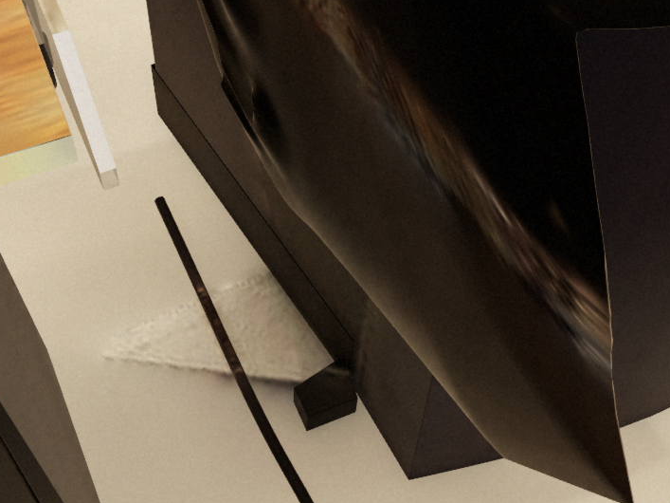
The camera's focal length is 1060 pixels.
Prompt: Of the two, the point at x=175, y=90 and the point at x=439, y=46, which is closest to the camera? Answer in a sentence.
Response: From the camera's viewpoint, the closer of the point at x=175, y=90 and the point at x=439, y=46 is the point at x=439, y=46.

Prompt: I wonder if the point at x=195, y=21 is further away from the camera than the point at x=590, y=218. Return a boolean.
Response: True

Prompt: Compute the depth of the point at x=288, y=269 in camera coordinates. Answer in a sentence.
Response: In this image, the depth of the point at x=288, y=269 is roughly 0.845 m.

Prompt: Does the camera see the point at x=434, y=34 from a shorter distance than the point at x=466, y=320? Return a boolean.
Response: True

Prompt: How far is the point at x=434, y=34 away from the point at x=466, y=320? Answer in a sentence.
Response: A straight line from the point at x=434, y=34 to the point at x=466, y=320 would be 0.159 m long.

